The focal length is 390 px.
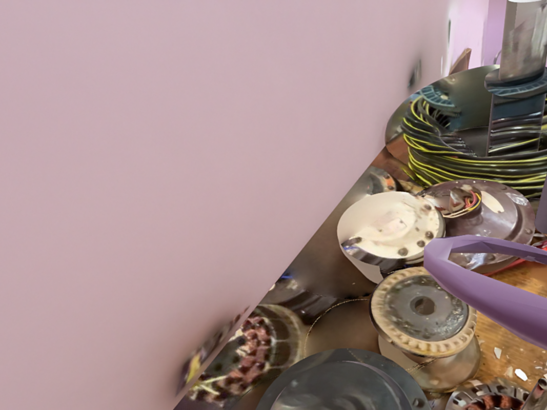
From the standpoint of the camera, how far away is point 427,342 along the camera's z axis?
1.404 ft

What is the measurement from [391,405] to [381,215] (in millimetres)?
268

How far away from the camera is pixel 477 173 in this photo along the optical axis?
67.9 centimetres

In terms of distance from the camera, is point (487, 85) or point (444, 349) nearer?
point (444, 349)

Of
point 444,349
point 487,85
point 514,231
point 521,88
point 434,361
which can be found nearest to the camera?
point 444,349

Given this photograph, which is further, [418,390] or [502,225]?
[502,225]

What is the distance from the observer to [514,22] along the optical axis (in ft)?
1.88

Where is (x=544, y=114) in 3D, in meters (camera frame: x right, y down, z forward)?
(0.512, -0.171, 0.714)

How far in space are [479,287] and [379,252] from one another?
0.51 m

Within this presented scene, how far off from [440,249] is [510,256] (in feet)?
1.71

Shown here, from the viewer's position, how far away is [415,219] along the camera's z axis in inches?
22.36

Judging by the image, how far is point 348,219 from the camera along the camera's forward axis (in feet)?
2.03

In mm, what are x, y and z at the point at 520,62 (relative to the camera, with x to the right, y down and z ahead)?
(391, -225, 599)

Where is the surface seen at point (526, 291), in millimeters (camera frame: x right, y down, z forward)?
(35, 12, 53)

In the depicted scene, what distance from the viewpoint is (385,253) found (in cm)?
54.2

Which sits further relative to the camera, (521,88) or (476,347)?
(521,88)

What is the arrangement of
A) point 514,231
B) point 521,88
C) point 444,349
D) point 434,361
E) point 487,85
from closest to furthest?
1. point 444,349
2. point 434,361
3. point 514,231
4. point 521,88
5. point 487,85

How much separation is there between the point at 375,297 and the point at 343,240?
11.8 centimetres

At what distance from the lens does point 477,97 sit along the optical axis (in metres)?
0.79

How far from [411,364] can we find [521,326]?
1.656 feet

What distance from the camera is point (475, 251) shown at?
0.15 meters

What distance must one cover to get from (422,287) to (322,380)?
0.17 m

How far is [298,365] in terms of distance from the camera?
0.49 meters
